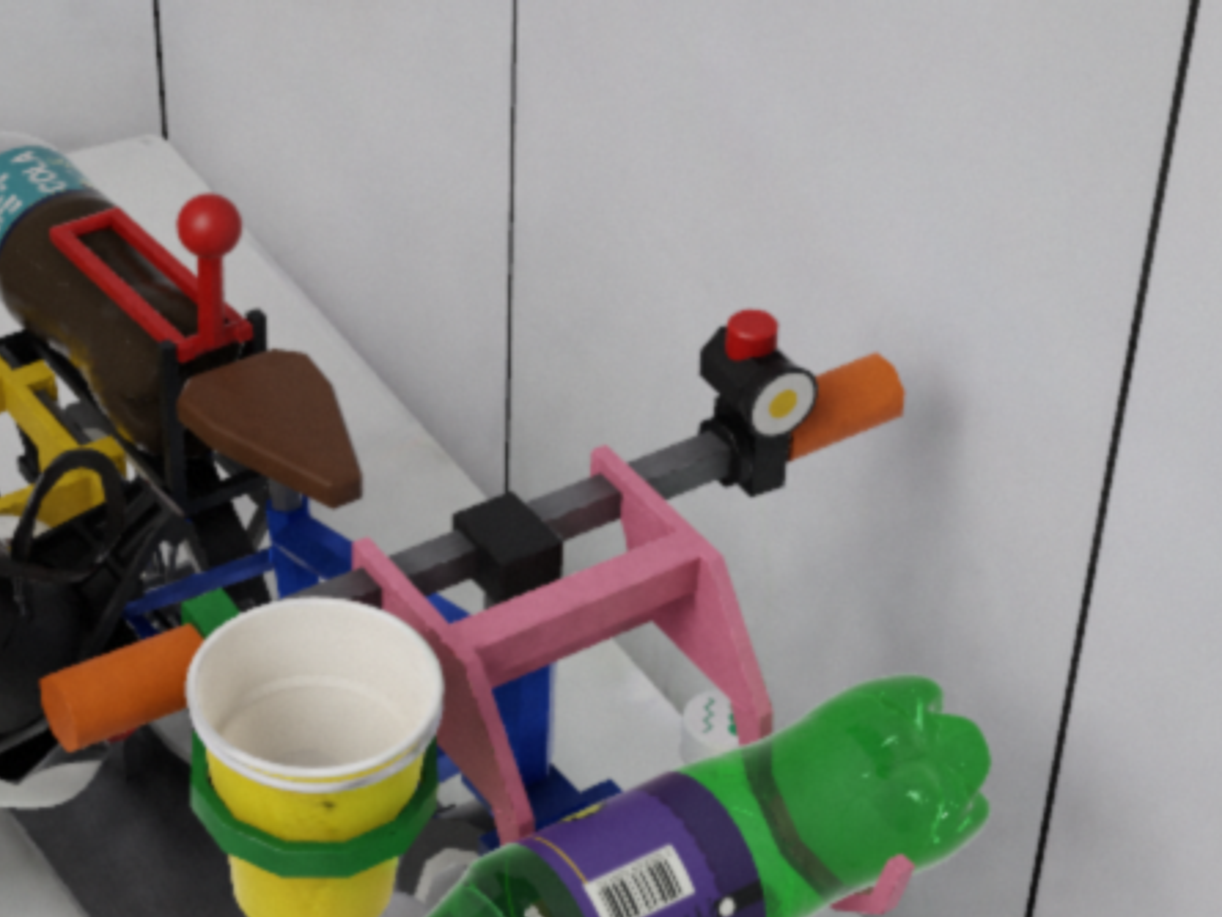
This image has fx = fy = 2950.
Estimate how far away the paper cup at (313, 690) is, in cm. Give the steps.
Physical span ~ 7.4 cm
Edge pixels: (186, 690), (444, 690)
Span in the image = 444 - 186 = 258 px
Depth = focal length * physical span / span in the image = 2950 * 7.4 / 258 = 84.6 cm
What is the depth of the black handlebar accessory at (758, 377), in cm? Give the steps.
Physical span ~ 5.6 cm
Edge pixels: (737, 313), (786, 463)
Span in the image = sqrt((786 - 737)**2 + (463 - 313)**2) = 158 px
Depth = focal length * physical span / span in the image = 2950 * 5.6 / 158 = 104.6 cm
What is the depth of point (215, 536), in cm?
116.7
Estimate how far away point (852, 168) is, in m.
1.072
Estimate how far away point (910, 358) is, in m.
1.078
